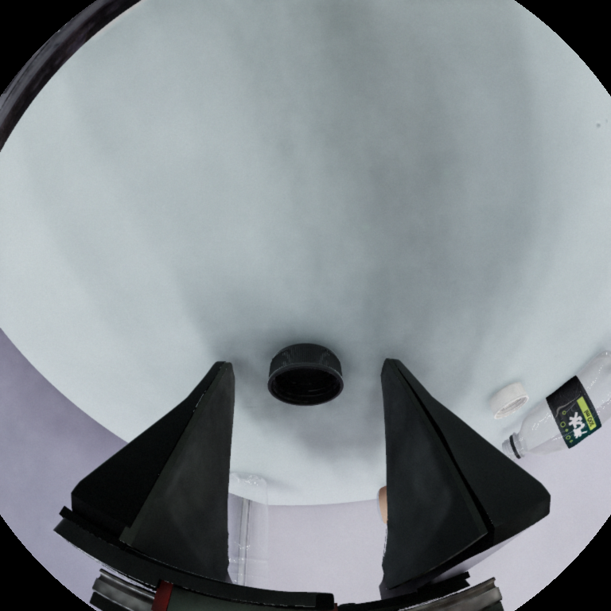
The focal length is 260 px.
Prompt: What's the actual width across the black bottle cap @ [317, 371]? A rough figure will do.
Response: roughly 0.03 m

Prompt: Estimate the real-world distance between the clear bottle @ [539, 433] and the white bottle cap @ [507, 394]. A rough figure will do.
Response: roughly 0.11 m

